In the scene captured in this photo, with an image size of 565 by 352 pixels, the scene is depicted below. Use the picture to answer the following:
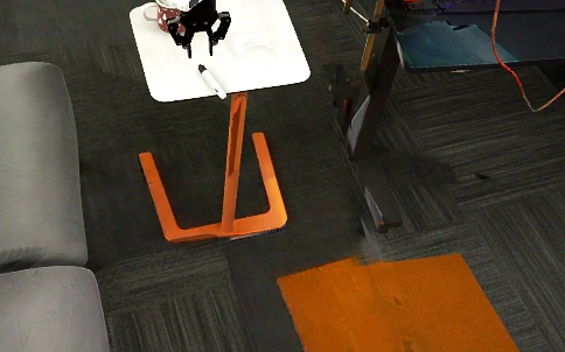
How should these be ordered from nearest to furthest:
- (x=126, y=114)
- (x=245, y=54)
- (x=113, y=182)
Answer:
(x=245, y=54)
(x=113, y=182)
(x=126, y=114)

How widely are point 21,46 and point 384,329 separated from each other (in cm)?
175.3

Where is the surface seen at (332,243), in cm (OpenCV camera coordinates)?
(16.1, 21.8, 200.8)

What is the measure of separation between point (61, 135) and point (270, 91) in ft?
3.176

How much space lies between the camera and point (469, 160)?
2.278 metres

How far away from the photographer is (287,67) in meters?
1.557

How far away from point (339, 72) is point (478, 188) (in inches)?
25.76

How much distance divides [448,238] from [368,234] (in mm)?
269

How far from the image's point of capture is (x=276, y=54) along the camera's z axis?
1582 millimetres

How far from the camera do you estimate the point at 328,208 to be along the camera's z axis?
2089 millimetres

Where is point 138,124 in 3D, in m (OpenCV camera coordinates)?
(-0.526, -0.190, 2.227)

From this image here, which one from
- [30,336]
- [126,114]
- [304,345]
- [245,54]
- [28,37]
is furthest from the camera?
[28,37]

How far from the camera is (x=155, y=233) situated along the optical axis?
6.435 ft

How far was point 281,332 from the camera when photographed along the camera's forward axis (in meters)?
1.806

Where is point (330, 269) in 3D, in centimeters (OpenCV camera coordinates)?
(15.2, 29.7, 194.8)

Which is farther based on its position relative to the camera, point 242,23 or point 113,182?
point 113,182

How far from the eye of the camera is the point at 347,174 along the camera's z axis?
2.184 meters

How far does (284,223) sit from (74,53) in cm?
112.3

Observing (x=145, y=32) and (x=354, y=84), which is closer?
(x=145, y=32)

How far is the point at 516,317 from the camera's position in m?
1.915

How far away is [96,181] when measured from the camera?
6.757 ft

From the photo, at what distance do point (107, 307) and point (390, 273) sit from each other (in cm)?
87.8

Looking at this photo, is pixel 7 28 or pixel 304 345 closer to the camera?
pixel 304 345
